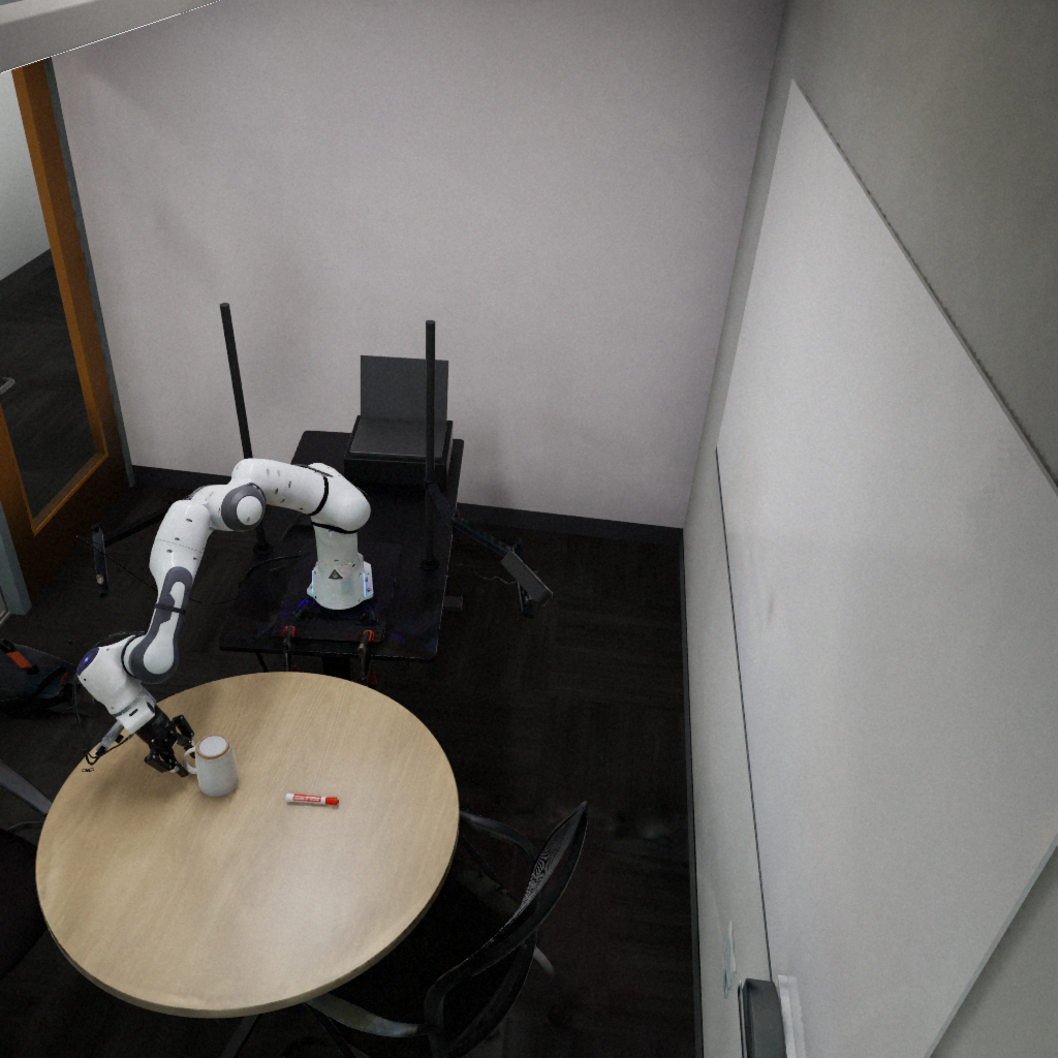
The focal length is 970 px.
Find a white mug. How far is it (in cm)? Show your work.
Pixel: (211, 764)
Endpoints: (197, 778), (233, 752)
Size in the image = sqrt((233 - 197)**2 + (778 - 752)**2) = 44 px
Real size ~ 10.1 cm
Depth = focal length * real size / size in the image = 970 * 10.1 / 44 = 222.7 cm
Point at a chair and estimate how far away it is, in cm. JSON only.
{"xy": [397, 1020], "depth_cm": 211.6}
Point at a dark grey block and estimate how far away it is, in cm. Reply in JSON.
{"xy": [757, 1021], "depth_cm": 163.5}
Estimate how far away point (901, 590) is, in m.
1.356
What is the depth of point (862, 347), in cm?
170.5
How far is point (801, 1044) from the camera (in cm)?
158.4
